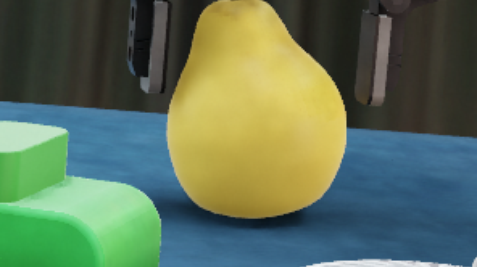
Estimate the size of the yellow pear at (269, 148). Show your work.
True span ≈ 7.8 cm
Endpoints: (190, 54), (314, 201)
Span in pixels = sqrt((314 - 190)^2 + (201 - 54)^2) = 192 px
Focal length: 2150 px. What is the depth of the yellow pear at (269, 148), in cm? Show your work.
Distance = focal length * true span / span in pixels = 2150 * 7.8 / 192 = 87.3 cm
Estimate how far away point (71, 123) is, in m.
1.069
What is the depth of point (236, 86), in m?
0.855
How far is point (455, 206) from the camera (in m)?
0.939
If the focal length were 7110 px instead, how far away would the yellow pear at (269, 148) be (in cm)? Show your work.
Distance = focal length * true span / span in pixels = 7110 * 7.8 / 192 = 288.8 cm
